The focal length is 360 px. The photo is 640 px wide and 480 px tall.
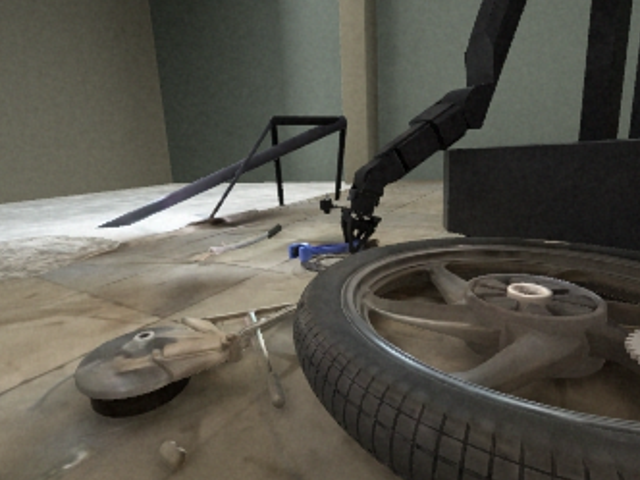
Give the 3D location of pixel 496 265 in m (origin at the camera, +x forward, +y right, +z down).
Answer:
(0.677, 0.323, 0.045)

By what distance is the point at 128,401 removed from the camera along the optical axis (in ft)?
1.229

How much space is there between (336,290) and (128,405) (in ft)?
0.925

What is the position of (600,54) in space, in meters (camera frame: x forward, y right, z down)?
(0.828, 0.635, -0.422)

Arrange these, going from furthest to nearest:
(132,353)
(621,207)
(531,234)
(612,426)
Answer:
(531,234) → (621,207) → (132,353) → (612,426)

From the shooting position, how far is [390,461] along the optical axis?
11.09 inches

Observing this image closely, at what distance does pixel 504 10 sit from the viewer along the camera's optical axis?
826 millimetres

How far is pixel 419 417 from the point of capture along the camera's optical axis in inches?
10.60

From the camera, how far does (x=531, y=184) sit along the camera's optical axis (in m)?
0.750

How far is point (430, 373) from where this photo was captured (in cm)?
32.1

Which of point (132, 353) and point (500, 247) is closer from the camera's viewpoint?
point (132, 353)

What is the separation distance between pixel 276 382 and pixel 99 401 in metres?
0.190

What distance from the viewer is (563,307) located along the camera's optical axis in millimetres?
436

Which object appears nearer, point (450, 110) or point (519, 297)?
point (519, 297)

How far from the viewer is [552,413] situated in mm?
270

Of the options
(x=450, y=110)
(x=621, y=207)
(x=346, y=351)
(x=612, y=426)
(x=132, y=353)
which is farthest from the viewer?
(x=450, y=110)

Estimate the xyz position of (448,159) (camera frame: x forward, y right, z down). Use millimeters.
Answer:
(905, 319, -205)

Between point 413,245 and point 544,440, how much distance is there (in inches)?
19.09

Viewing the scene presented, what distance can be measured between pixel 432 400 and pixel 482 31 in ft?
2.921

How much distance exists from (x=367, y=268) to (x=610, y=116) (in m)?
0.727

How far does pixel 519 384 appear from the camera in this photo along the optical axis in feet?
1.167

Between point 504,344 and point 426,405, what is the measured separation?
21.0cm
